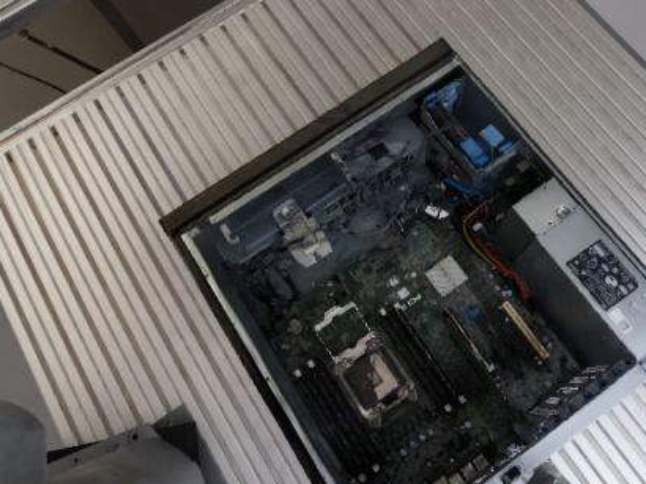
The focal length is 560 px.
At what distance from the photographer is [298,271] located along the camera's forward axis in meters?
0.809

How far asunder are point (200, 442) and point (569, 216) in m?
0.547

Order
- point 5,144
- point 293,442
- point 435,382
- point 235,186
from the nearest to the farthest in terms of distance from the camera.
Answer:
point 293,442, point 235,186, point 435,382, point 5,144

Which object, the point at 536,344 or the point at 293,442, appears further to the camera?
the point at 536,344

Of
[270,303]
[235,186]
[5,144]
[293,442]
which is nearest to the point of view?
[293,442]

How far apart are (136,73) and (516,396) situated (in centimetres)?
76.6

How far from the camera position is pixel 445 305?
2.480ft

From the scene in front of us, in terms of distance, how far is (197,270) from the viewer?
661 millimetres

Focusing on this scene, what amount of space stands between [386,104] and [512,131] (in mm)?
158

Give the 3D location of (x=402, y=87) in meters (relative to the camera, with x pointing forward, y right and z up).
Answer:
(0.680, 0.099, 0.191)

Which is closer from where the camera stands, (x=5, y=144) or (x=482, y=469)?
(x=482, y=469)

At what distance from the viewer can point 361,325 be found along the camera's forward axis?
767mm

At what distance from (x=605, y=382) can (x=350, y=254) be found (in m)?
0.364

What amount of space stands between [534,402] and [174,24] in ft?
5.751

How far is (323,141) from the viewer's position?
2.225 feet

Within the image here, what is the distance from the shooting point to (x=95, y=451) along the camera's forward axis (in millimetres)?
768

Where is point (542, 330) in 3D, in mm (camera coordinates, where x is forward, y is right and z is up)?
(728, 290, -116)

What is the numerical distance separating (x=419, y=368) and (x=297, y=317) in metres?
0.178

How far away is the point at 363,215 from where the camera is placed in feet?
2.678

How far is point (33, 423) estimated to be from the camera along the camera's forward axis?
1.498 ft

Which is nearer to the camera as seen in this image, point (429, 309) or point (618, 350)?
point (618, 350)

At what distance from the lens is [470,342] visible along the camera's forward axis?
0.671 metres

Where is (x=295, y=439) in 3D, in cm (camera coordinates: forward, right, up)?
(60.0, -2.6, -20.1)
